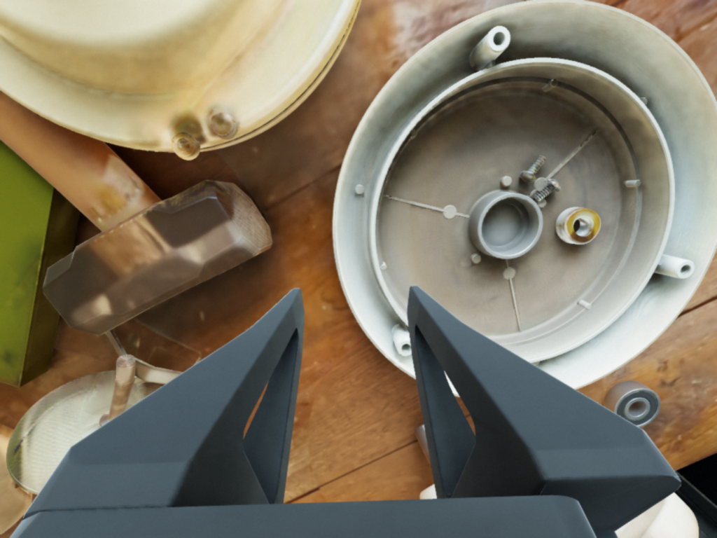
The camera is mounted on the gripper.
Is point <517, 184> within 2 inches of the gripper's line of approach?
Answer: no
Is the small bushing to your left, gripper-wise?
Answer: no
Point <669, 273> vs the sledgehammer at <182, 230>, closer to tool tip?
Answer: sledgehammer
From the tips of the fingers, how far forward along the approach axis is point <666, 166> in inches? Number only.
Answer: 2.5
